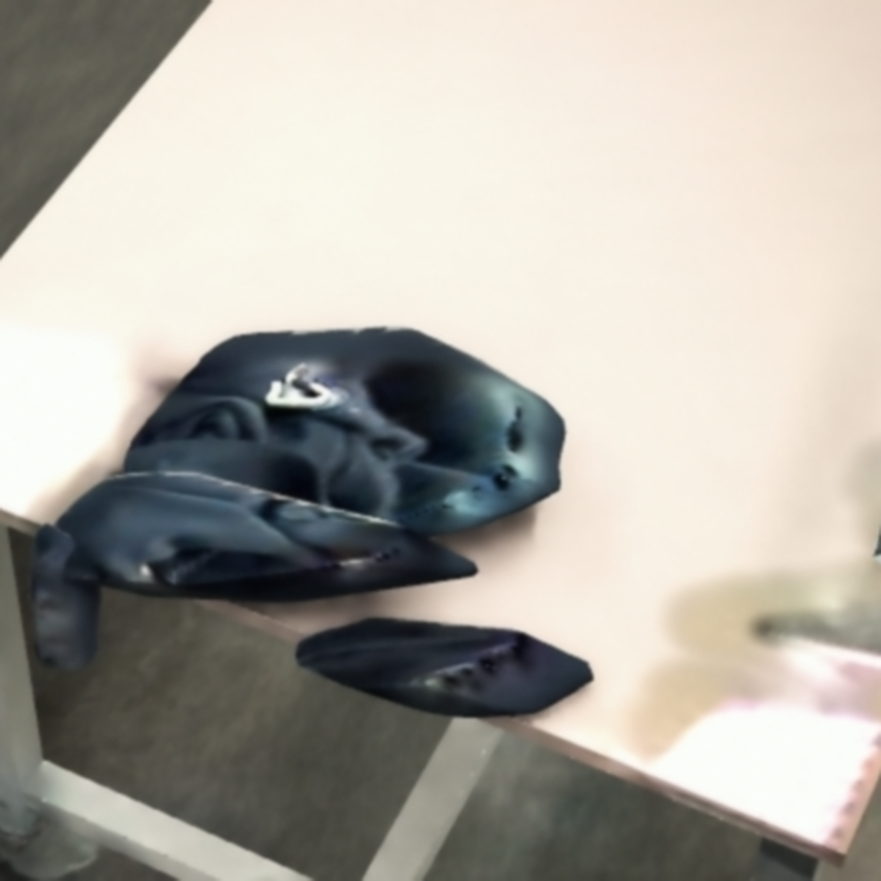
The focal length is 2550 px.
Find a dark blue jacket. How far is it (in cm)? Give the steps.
Position in the image: (262, 468)
Edge pixels: (37, 531), (554, 408)
Size in pixels = sqrt((554 - 37)^2 + (531 - 408)^2) = 531 px
Real size ≈ 46.9 cm
Depth = focal length * real size / size in pixels = 2550 * 46.9 / 531 = 225.2 cm
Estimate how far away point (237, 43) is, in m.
2.696
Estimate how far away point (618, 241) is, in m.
2.502
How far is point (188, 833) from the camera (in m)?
2.775
